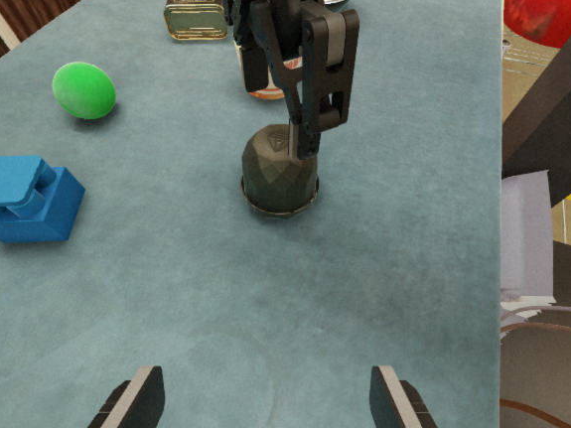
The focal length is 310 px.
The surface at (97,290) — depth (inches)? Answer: 10.8 inches
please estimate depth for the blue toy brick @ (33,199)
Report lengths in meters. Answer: 0.267 meters
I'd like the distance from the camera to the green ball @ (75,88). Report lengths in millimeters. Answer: 352 millimeters
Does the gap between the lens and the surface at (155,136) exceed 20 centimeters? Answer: yes
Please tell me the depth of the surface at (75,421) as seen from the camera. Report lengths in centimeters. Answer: 22.0 centimeters
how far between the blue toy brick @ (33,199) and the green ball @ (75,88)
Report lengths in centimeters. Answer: 15.4 centimeters
